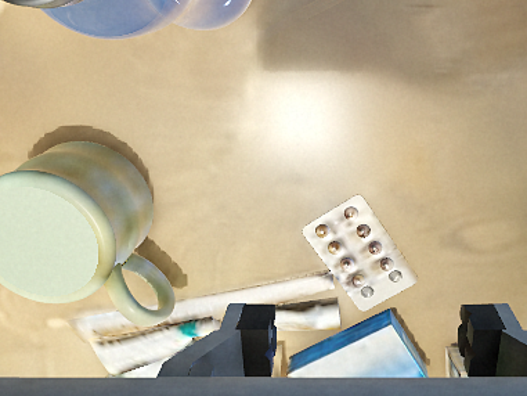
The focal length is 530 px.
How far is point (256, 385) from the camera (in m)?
0.118
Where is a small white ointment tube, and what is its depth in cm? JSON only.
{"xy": [328, 309], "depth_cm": 45.6}
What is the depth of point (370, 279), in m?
0.452
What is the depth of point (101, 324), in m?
0.472
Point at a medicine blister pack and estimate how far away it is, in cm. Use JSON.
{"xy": [353, 245], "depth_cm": 44.0}
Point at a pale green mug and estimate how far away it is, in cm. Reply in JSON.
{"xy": [44, 227], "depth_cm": 35.3}
